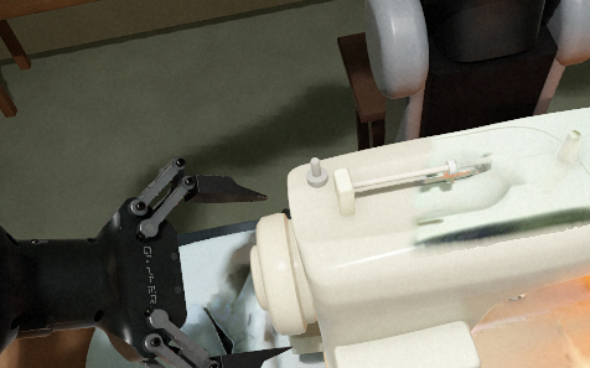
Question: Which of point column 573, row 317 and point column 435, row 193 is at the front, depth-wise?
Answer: Point column 435, row 193.

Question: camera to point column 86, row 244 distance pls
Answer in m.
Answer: 0.303 meters.

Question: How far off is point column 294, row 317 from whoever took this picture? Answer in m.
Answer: 0.365 meters.

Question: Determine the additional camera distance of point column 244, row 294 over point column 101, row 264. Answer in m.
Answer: 0.339 meters.

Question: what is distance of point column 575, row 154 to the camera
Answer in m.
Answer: 0.336 meters.

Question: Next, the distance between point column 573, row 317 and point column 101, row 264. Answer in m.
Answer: 0.400 meters.

